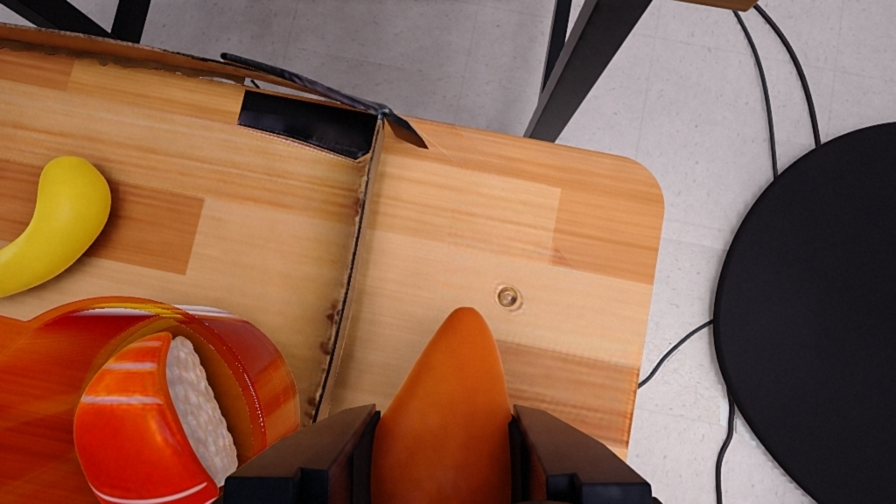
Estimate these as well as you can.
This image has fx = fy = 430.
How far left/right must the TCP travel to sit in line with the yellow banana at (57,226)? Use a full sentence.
The left-right offset of the yellow banana at (57,226) with respect to the end effector is 12.8 cm left.

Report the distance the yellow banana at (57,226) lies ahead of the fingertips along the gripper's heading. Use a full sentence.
Depth-wise, along the approach, the yellow banana at (57,226) lies in front of the fingers by 3.3 cm.

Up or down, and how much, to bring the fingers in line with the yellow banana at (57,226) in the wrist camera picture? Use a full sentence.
To bring the jaws onto the yellow banana at (57,226) vertically in the wrist view, the gripper should travel 6.0 cm up.

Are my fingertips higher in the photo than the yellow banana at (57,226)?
No.

